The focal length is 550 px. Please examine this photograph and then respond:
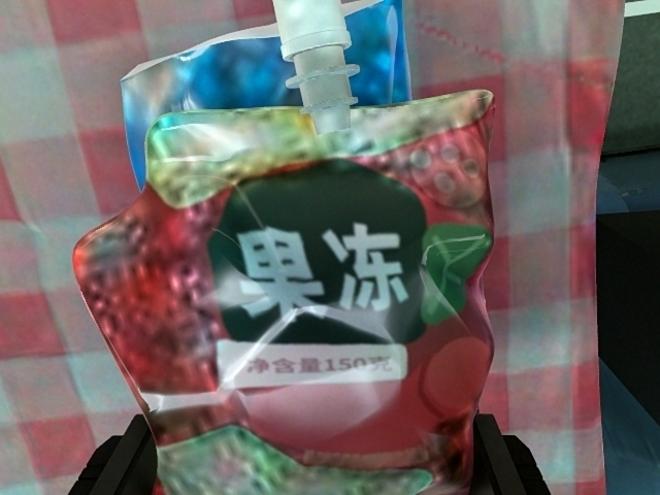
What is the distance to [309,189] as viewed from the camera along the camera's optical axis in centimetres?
11.9

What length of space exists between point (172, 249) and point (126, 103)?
59 mm

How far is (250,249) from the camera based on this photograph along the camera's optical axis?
0.381 feet

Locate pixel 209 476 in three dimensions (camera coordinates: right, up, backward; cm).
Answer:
(-2.7, -5.2, -12.3)

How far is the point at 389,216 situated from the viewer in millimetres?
117

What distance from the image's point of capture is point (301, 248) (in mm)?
116

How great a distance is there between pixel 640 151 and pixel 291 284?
78.4 centimetres

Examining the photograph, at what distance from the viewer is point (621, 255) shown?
0.498m

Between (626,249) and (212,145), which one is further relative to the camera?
(626,249)

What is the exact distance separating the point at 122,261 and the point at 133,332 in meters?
0.016

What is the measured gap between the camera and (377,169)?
0.119 meters

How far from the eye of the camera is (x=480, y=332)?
0.402 ft

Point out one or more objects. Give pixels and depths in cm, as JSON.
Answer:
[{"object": "red pouch", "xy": [238, 303], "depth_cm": 11.7}]

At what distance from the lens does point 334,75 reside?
4.49 inches

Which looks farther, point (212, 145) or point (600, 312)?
point (600, 312)

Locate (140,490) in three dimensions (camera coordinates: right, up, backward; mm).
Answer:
(-42, -54, -123)

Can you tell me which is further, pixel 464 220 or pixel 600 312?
pixel 600 312

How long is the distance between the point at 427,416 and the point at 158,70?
108 mm
